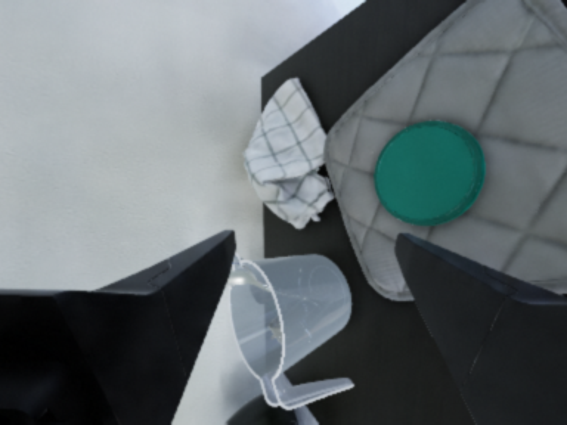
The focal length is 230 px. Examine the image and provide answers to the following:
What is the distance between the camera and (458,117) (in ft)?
0.566

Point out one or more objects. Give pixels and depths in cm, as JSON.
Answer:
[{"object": "clear jug", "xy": [316, 309], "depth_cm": 24.4}, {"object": "checked towel", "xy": [296, 180], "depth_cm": 31.8}, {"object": "green lid", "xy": [452, 167], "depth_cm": 17.4}]

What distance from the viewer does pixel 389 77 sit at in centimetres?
21.6

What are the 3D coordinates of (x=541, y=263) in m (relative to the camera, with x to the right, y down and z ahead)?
(0.164, 0.033, 0.142)

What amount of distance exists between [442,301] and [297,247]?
1.019 ft

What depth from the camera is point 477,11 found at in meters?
0.159

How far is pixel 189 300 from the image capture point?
7.2cm

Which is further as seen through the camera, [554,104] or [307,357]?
[307,357]

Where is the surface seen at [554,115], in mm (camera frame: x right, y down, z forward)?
(160, -57, 132)

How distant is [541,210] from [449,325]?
134 mm

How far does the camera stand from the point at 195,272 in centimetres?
7.5

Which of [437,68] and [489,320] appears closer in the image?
[489,320]

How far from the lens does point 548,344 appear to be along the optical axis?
1.81 inches

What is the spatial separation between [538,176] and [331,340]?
296mm

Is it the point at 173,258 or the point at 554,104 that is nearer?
the point at 173,258

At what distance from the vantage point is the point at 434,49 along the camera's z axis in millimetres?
184

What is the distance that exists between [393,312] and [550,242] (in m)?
0.150

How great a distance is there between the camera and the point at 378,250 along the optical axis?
23.7 centimetres
